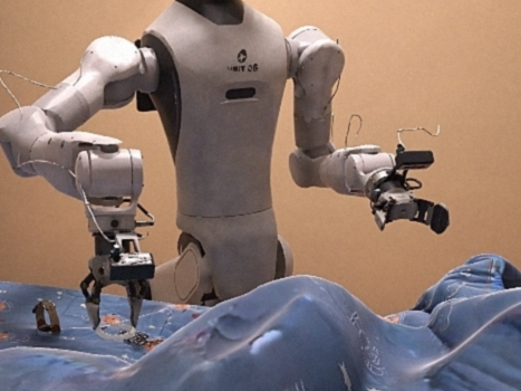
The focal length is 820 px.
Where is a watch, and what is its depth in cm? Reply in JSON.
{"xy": [39, 316], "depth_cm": 148.4}
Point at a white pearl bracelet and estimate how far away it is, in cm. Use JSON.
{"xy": [115, 336], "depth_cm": 127.6}
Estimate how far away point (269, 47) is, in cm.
174.2
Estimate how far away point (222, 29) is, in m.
1.715
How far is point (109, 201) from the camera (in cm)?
131.3
